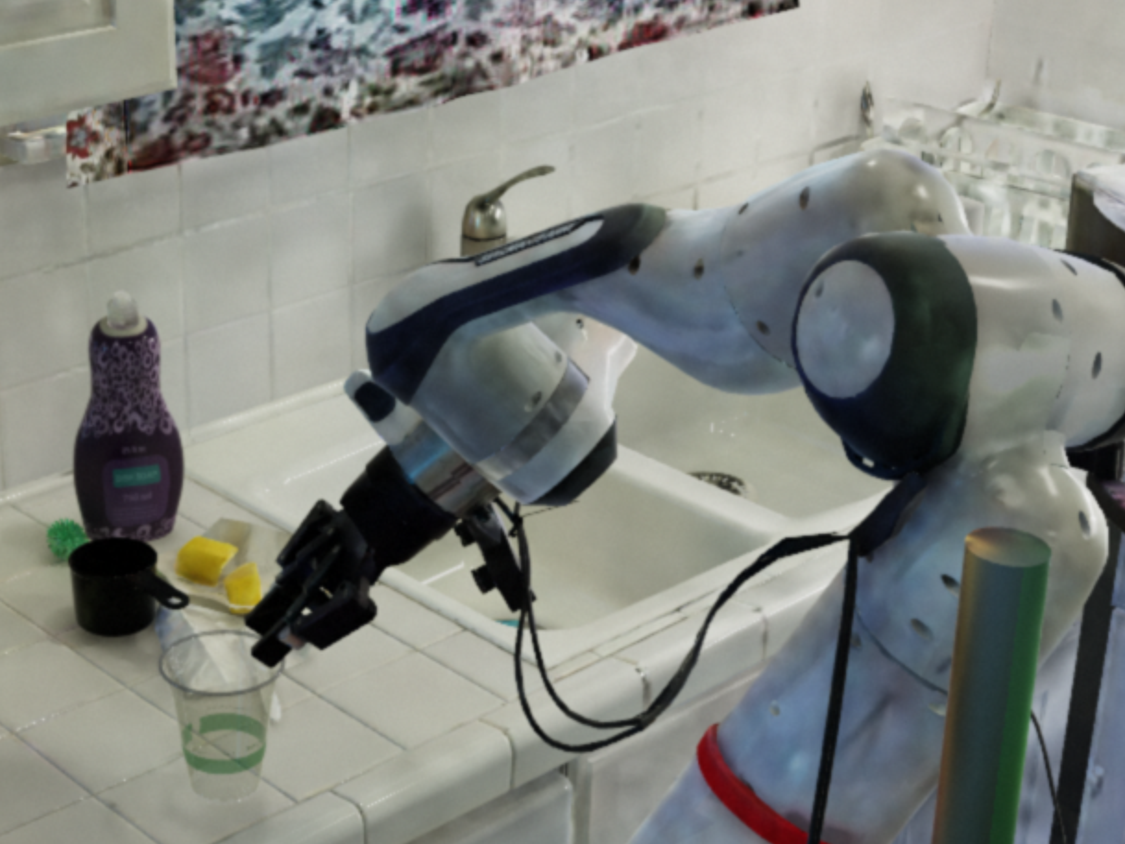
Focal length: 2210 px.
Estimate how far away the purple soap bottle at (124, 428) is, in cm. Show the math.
True size ≈ 9.3 cm
Edges: (78, 428), (178, 428)
Apparent size = 178 - 78 = 100 px
Depth = focal length * true size / apparent size = 2210 * 9.3 / 100 = 205.5 cm
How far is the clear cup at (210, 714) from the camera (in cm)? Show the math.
True size ≈ 12.8 cm
Edges: (194, 795), (228, 629)
Apparent size = sqrt((228 - 194)^2 + (795 - 629)^2) = 169 px
Depth = focal length * true size / apparent size = 2210 * 12.8 / 169 = 167.4 cm
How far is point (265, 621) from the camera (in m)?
1.633
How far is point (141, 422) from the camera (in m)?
2.021
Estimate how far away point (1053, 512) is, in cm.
107.7
